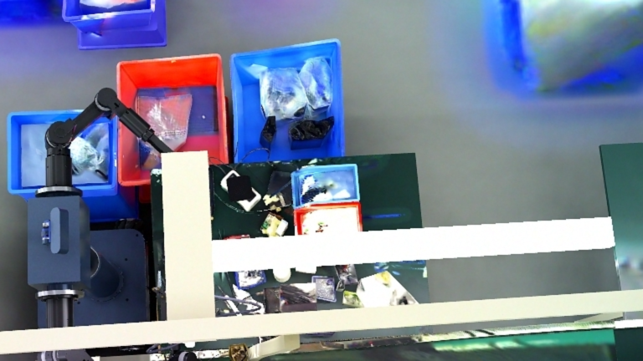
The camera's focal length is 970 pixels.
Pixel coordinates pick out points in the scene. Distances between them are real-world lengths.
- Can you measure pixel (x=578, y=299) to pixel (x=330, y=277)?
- I get 1.34 metres.
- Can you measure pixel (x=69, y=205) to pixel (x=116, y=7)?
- I get 1.60 metres.
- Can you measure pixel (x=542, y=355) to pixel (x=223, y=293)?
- I get 1.36 metres.
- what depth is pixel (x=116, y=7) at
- I'd estimate 4.71 metres.
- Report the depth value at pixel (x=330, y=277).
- The camera is 4.01 metres from pixel (x=330, y=277).
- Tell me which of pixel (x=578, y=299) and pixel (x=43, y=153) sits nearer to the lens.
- Pixel (x=578, y=299), I think.
